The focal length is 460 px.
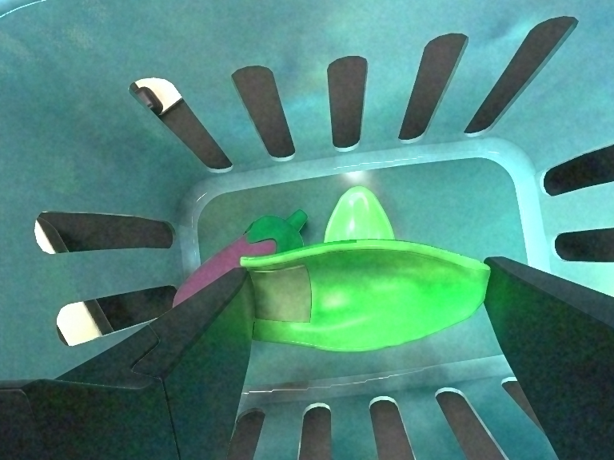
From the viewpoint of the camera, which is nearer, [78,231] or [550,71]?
[550,71]

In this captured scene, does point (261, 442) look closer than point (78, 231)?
Yes

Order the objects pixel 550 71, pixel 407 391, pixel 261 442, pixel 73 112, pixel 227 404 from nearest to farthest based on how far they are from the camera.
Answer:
pixel 227 404 < pixel 73 112 < pixel 550 71 < pixel 261 442 < pixel 407 391

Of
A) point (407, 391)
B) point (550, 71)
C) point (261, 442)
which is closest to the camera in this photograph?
point (550, 71)

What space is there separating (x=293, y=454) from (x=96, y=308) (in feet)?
0.356

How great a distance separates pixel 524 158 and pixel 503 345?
147 millimetres

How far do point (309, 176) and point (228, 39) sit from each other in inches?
3.95

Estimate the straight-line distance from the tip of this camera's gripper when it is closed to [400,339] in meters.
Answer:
0.017

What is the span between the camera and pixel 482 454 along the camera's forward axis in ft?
0.727

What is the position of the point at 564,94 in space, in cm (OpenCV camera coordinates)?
(9.9, -5.2, 17.7)

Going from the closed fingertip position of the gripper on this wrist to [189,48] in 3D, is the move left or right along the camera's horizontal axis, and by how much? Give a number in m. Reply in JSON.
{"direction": "left", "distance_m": 0.048}

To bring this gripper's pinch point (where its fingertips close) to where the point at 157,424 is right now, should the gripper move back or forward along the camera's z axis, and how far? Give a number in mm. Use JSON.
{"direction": "back", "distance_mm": 53}

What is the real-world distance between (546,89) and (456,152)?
53mm

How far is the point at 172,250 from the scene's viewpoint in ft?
0.718

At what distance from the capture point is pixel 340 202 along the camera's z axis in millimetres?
219

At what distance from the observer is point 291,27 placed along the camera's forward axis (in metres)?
0.134

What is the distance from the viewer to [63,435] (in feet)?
0.134

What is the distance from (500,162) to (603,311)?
0.163 meters

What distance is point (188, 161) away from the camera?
0.672ft

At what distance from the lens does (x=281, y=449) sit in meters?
0.187

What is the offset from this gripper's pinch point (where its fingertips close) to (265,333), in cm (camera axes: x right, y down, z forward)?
(-2.4, 1.3, 0.1)

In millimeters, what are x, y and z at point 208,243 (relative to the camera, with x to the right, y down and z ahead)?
(-49, 7, 229)

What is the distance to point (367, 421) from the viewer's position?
0.652ft

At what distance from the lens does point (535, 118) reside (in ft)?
0.645

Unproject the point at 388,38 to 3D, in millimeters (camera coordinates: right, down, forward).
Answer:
(25, -60, 144)

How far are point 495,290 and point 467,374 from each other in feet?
0.439
